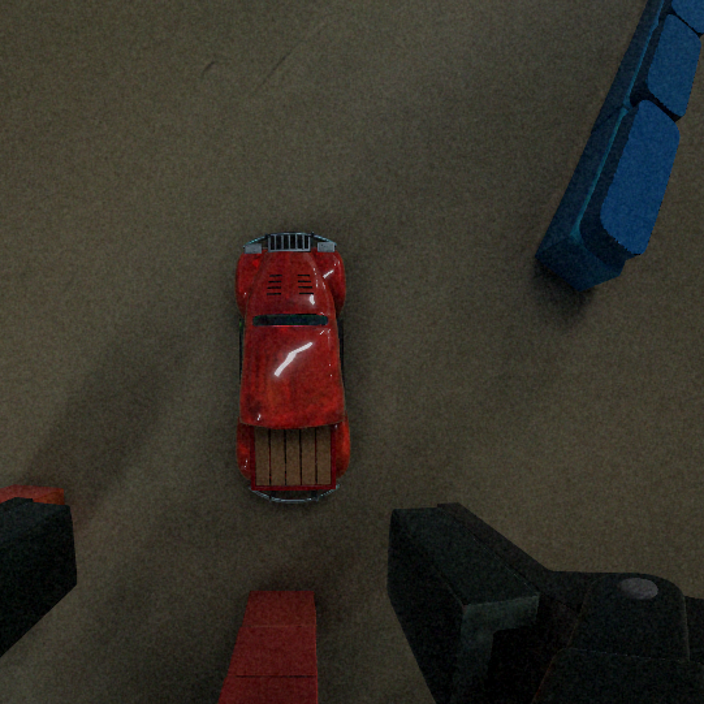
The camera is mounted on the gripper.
Question: How far is the blue block at pixel (620, 169) laterally from where the fingertips are? In cm, please. Answer in a sentence.
Answer: The lateral shift required before the jaws line up with the blue block at pixel (620, 169) is 16.0 cm to the right.

Question: Closer to the TCP: the red toy car or the red block at pixel (286, 608)? Answer in a sentence.
Answer: Given the red toy car and the red block at pixel (286, 608), the closer one to the gripper is the red toy car.

Question: Along the viewing direction, how far away is the point at (216, 488)? In cm, please. Answer in a sentence.
Answer: By my estimate, the point at (216, 488) is 22.5 cm from the camera.

Question: How far is the point at (83, 617) from the end of the gripper fingers? In cm, please. Answer in a sentence.
Answer: The distance from the fingertips to the point at (83, 617) is 17.5 cm.

